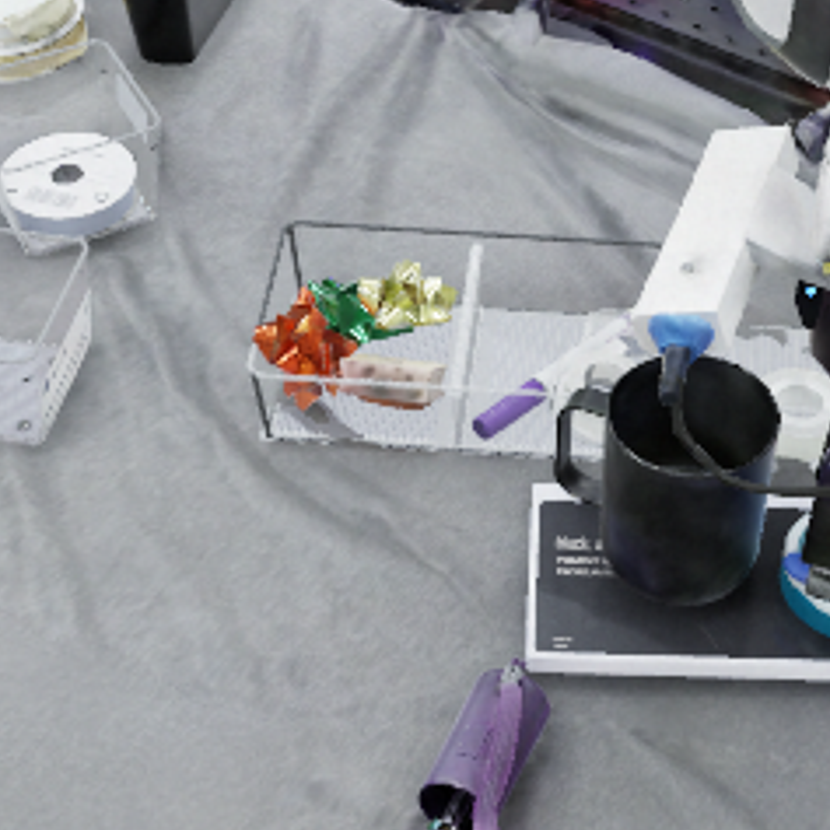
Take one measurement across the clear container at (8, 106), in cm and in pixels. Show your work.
Physical span: about 11.7 cm
Edge pixels: (40, 56), (92, 237)
Span in pixels = sqrt((92 - 40)^2 + (237 - 56)^2) = 188 px
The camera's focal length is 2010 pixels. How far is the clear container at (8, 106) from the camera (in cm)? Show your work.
Depth = focal length * physical span / span in pixels = 2010 * 11.7 / 188 = 125.1 cm
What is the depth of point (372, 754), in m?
0.956
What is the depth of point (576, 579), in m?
1.008
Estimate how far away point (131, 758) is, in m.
0.948
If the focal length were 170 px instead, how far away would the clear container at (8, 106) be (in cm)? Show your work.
Depth = focal length * physical span / span in pixels = 170 * 11.7 / 188 = 10.6 cm
